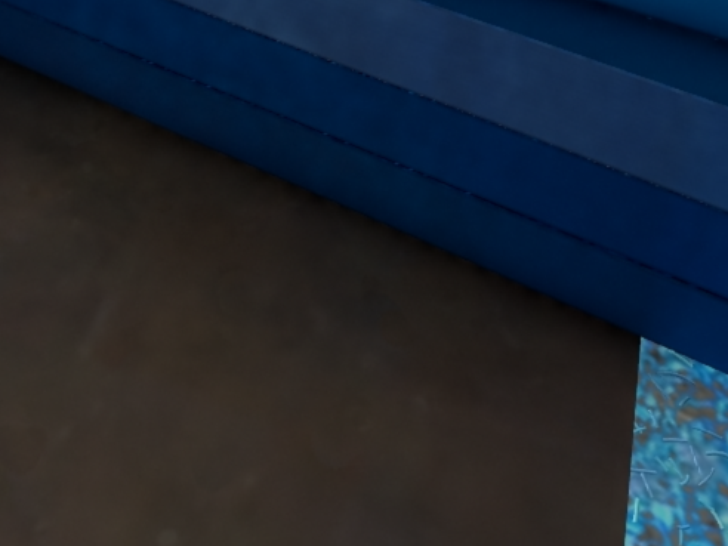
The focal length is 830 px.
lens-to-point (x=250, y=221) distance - 11.6 in
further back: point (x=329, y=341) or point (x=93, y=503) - Point (x=329, y=341)
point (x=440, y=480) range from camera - 9.9 in
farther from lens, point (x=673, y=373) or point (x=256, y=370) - Point (x=673, y=373)
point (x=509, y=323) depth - 11.2 in
